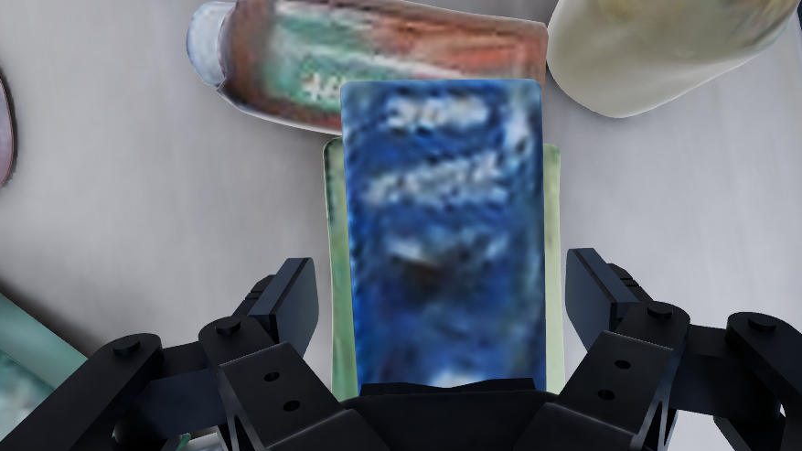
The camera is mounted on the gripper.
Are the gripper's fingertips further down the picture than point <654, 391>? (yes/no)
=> No
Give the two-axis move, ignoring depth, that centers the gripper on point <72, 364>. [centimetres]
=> 17.6 centimetres left and 7.6 centimetres down
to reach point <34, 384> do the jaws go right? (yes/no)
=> No
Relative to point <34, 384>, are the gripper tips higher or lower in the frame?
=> Higher
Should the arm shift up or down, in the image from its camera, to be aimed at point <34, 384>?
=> Down
